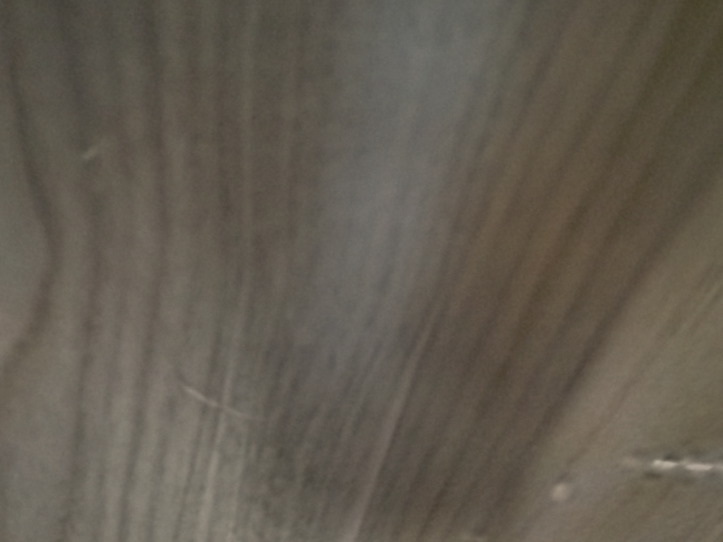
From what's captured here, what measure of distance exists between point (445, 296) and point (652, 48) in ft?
0.19

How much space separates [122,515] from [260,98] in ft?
0.41

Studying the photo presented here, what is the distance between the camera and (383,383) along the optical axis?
0.17 m

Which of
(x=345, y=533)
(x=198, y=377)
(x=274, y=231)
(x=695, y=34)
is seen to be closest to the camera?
(x=695, y=34)

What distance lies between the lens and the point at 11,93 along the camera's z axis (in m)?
0.13

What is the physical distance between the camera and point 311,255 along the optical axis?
0.15m

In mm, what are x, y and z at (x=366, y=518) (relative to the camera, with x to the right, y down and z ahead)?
(1, 61, 201)

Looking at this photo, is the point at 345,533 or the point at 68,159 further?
the point at 345,533

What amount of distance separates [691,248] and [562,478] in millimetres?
69

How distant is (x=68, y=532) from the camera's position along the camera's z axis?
0.21 metres

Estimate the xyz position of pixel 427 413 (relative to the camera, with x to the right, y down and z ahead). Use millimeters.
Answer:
(14, 31, 175)

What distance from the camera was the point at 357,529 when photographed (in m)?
0.20

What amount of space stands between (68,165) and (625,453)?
130 mm

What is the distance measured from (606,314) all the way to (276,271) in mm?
63

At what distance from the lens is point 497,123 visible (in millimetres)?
130

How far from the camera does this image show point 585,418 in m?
0.17

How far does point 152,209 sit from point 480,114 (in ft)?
0.19

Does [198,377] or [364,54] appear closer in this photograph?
[364,54]

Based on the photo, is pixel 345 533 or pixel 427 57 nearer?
pixel 427 57

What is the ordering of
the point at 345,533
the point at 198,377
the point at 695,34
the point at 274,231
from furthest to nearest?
the point at 345,533
the point at 198,377
the point at 274,231
the point at 695,34

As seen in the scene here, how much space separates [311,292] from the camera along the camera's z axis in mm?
155

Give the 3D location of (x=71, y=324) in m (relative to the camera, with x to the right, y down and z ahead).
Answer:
(-0.057, 0.011, 0.163)

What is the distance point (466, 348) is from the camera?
6.39 inches
